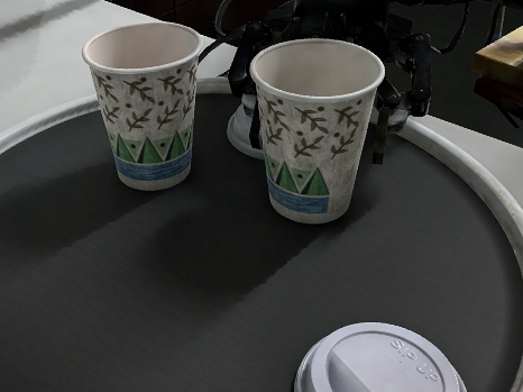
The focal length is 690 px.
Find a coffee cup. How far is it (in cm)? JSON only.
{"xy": [290, 76], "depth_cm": 51.1}
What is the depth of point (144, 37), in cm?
55.2
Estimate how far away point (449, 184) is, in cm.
53.2
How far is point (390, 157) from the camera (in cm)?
56.6
